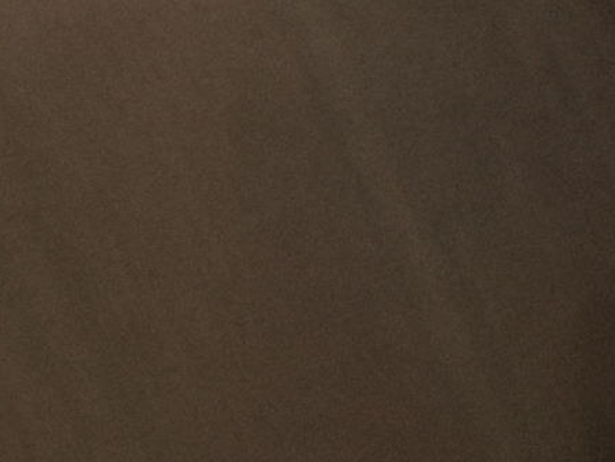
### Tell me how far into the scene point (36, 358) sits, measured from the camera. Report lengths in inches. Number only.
8.7

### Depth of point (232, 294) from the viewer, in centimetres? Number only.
22.0

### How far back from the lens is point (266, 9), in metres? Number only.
0.229

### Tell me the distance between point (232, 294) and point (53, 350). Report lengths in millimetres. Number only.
34

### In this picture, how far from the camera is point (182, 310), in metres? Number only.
0.220

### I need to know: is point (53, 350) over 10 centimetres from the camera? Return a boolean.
True

